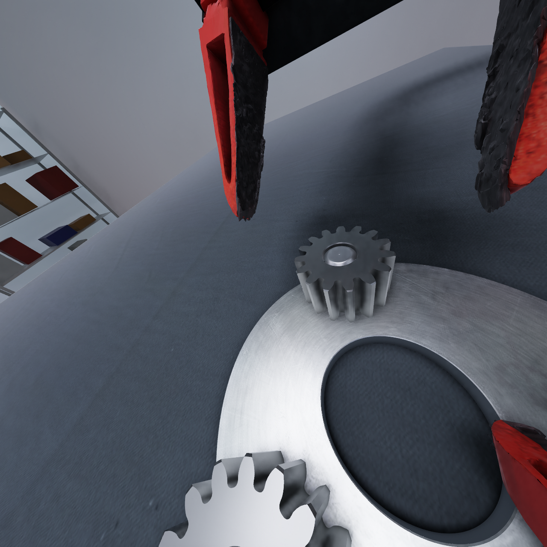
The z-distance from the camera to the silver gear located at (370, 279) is 66 mm.
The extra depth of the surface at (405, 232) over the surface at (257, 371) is 36 mm.
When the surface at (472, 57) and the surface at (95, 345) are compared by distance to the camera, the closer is the surface at (95, 345).
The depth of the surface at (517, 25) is 35 mm.
